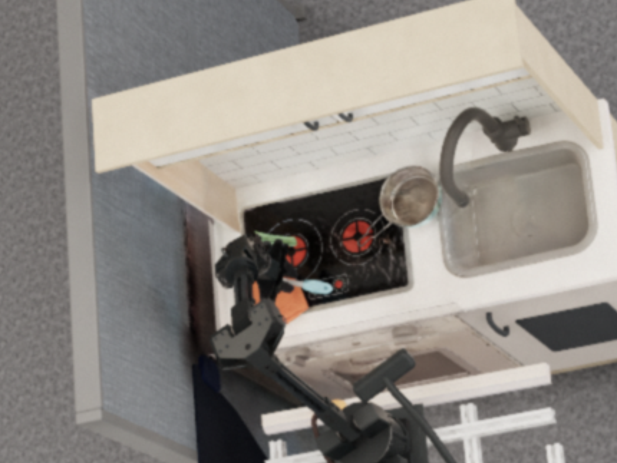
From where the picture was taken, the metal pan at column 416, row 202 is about 3.39 m away.
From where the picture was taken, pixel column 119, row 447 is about 4.23 m away.
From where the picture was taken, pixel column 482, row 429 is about 3.25 m away.
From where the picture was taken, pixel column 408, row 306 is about 3.36 m away.
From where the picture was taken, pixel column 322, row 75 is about 3.03 m away.
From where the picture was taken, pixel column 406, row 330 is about 3.40 m away.
